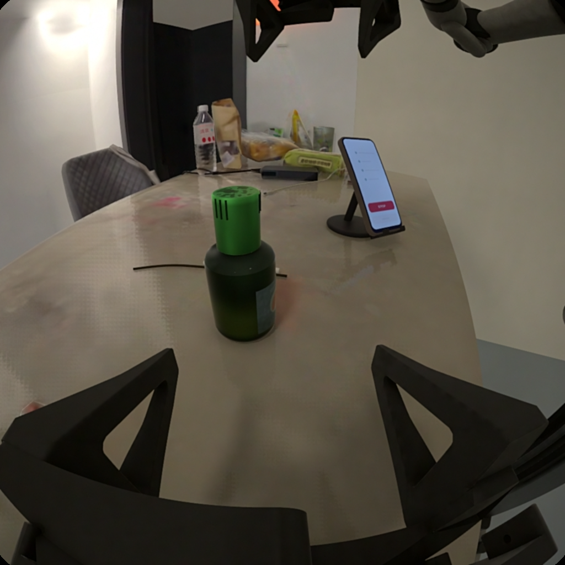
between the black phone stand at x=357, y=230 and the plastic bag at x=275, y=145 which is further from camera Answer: plastic bag
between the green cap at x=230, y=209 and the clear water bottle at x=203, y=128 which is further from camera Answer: clear water bottle
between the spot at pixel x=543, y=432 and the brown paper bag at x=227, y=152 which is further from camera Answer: brown paper bag at x=227, y=152
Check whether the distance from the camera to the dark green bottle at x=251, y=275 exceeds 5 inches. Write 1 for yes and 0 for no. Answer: 1
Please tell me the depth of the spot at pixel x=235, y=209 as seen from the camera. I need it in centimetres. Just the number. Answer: 18.3
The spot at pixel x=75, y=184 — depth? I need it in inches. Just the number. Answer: 32.3
